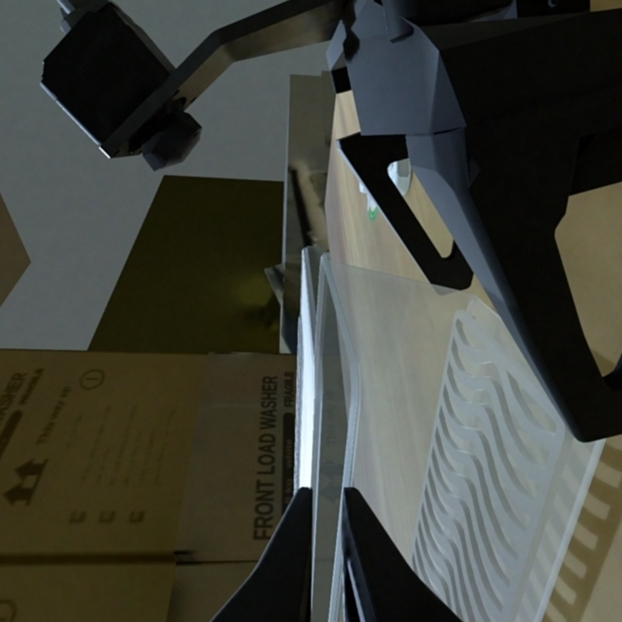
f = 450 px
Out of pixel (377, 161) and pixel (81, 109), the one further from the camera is pixel (377, 161).
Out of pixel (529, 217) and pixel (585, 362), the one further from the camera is pixel (585, 362).
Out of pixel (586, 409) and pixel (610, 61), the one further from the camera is pixel (586, 409).
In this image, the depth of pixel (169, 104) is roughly 11 centimeters.
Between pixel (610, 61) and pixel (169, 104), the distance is 10 centimeters.
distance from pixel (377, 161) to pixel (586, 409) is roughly 12 centimeters
